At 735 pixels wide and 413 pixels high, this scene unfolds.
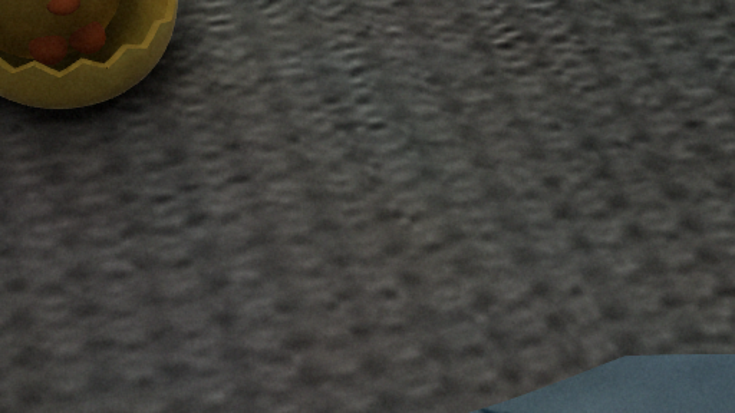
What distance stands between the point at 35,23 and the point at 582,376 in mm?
124

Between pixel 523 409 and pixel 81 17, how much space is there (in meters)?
0.116

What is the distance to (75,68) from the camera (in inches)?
11.53

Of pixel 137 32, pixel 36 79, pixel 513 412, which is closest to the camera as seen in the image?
pixel 513 412

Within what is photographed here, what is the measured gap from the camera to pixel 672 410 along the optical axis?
268 millimetres

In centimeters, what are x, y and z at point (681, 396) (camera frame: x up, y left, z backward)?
(-3.3, -5.5, -27.0)

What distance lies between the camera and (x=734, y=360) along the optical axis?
0.907 feet

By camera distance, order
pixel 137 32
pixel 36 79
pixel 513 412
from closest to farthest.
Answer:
1. pixel 513 412
2. pixel 36 79
3. pixel 137 32

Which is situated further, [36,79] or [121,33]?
[121,33]

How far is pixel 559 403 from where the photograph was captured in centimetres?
26.9

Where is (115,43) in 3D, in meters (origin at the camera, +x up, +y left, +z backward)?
(0.034, 0.052, -0.320)

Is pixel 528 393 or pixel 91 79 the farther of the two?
pixel 91 79

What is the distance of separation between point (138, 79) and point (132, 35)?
0.018 metres

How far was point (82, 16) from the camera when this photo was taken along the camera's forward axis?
0.994 feet

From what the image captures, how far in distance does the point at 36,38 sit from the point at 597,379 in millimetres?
126

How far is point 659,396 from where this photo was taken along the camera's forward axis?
0.886 ft

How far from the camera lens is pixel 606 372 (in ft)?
0.899

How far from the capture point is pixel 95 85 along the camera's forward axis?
0.298 metres

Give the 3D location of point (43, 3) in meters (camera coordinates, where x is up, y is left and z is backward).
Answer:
(0.039, 0.062, -0.297)

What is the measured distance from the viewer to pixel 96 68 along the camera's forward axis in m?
0.295

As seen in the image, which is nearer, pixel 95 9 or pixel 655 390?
pixel 655 390
